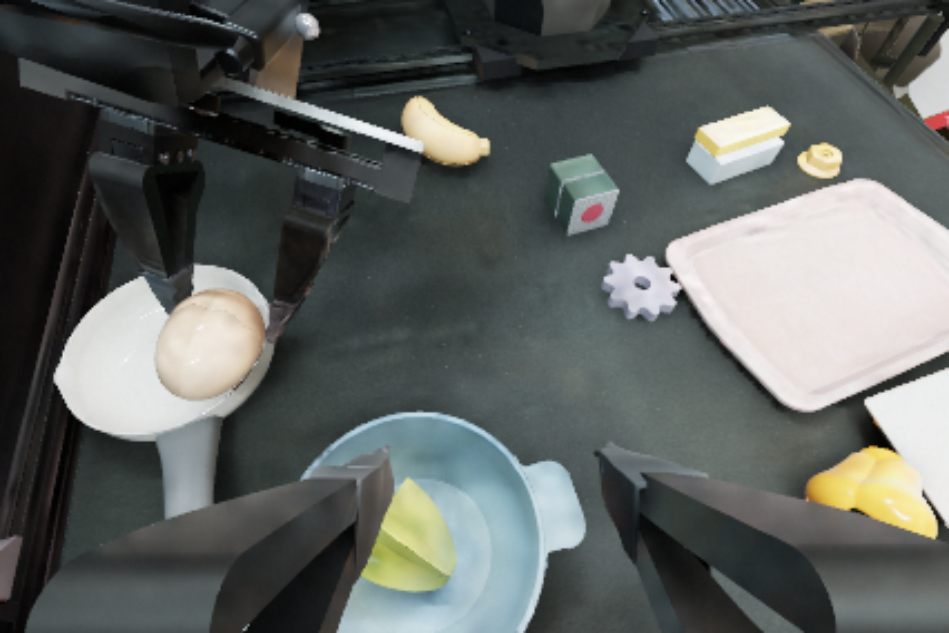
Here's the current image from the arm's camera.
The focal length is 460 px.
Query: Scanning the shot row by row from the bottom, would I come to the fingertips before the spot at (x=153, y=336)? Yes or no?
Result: Yes
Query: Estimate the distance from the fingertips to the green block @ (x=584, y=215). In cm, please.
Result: 26.4
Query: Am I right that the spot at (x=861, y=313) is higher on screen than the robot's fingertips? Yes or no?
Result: Yes
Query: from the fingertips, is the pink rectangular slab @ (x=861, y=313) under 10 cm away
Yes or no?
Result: No
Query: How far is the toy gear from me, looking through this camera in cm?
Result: 33.1
